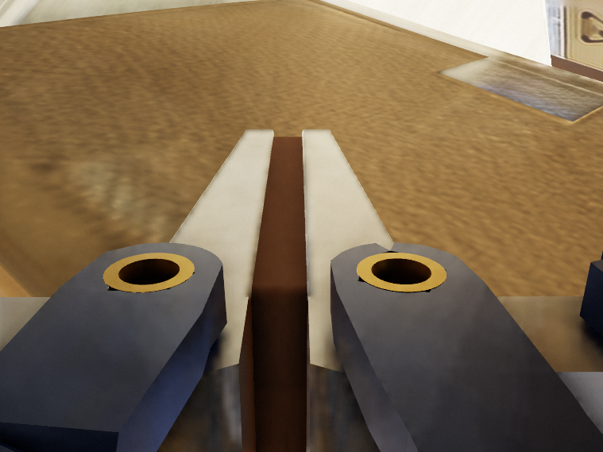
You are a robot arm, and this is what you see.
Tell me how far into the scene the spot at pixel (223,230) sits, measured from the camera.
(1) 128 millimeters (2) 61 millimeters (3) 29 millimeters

(2)

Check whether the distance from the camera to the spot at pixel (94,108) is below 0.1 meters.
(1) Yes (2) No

(2)

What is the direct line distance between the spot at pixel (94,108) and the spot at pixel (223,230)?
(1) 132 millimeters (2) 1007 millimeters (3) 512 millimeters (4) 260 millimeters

(1)

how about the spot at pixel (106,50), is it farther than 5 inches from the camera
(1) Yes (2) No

(1)

